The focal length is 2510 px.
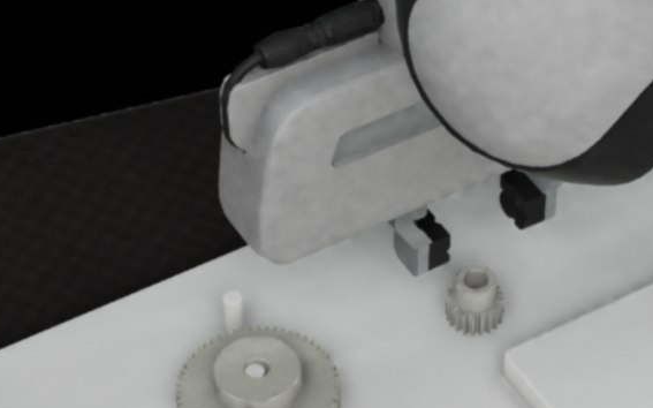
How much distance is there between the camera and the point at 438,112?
72.3 cm

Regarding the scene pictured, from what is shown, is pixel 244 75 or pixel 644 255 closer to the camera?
pixel 244 75

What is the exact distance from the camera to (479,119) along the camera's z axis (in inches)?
27.80

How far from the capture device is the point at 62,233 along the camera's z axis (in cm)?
103.6

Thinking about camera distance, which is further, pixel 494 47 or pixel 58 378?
pixel 58 378

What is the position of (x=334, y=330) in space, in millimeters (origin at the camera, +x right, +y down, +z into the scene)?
(3, 50, 987)

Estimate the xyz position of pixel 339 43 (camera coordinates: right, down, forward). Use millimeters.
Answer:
(4, -54, 848)

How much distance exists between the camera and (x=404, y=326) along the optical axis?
38.89 inches

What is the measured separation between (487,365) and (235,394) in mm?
103

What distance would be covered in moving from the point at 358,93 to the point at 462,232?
0.19m

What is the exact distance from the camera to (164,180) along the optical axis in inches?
41.57

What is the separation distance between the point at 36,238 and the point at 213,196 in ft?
0.25

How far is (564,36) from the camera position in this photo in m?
0.68

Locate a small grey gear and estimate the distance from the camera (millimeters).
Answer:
(469, 303), 975 millimeters

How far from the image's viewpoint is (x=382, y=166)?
880mm

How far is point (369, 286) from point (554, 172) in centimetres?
29.8

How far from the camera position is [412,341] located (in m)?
0.98

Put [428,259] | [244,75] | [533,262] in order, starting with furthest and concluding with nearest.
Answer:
1. [533,262]
2. [428,259]
3. [244,75]
